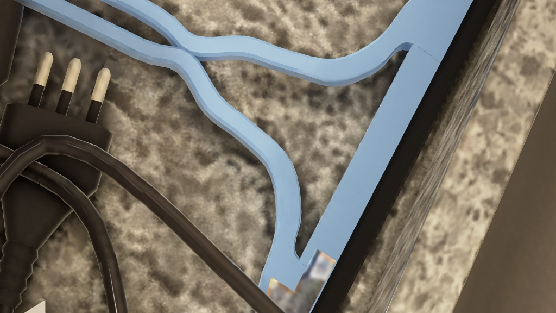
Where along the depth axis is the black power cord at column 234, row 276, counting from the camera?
The depth is 0.593 m.
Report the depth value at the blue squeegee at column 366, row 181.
That's 0.652 m.
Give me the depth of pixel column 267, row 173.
Depth: 0.660 m.
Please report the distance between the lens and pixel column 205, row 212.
Depth: 0.655 m.
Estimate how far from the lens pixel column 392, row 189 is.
It's roughly 0.659 m from the lens.
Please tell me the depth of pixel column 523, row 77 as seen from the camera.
I'd estimate 0.619 m.
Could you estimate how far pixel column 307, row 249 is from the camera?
Approximately 0.643 m.
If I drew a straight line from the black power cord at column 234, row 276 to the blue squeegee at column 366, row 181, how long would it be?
0.077 m or so.
